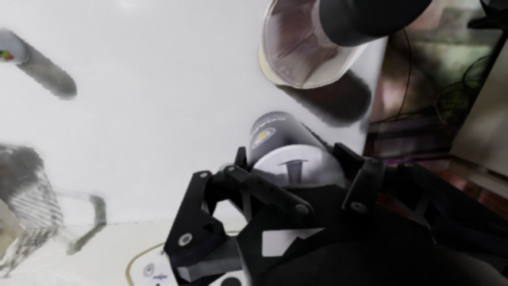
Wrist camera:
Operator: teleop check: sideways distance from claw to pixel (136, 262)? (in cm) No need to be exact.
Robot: 24 centimetres left
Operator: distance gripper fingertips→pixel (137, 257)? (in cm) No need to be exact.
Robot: 33 centimetres
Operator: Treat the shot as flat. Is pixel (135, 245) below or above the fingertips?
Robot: below
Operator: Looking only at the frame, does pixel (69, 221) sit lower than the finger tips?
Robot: yes
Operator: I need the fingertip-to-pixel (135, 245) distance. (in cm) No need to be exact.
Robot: 34 centimetres
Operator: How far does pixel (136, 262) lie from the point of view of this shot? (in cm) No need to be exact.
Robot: 28 centimetres
